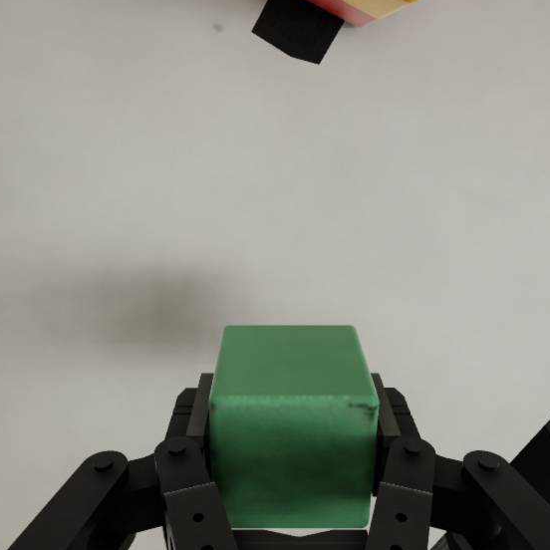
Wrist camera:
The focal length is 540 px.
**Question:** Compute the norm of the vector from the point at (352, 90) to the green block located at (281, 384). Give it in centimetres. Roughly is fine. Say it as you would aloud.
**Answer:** Thirteen centimetres.

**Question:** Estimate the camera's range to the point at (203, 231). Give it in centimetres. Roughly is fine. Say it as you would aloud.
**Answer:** Twenty-four centimetres.

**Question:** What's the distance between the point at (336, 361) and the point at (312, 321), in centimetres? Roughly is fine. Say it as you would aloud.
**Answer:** Nine centimetres.

